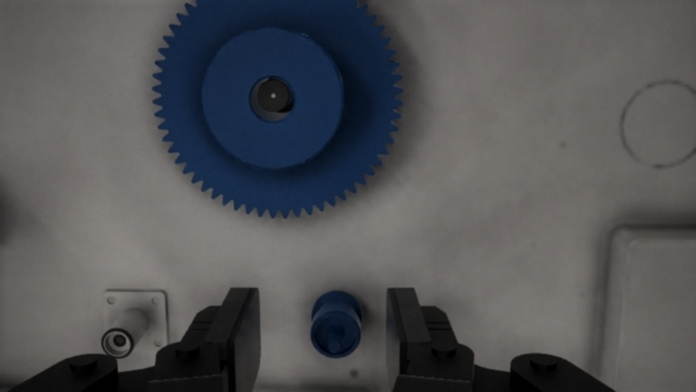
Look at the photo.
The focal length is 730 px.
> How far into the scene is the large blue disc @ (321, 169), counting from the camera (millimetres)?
roughly 185 mm
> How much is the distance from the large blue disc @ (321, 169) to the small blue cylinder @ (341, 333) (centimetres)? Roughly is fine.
roughly 4 cm
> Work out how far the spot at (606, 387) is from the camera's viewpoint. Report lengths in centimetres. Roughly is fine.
roughly 13 cm
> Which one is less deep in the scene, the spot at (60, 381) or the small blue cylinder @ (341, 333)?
the spot at (60, 381)
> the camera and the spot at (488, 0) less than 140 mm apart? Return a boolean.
false
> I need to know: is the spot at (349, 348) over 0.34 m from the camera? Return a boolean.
false
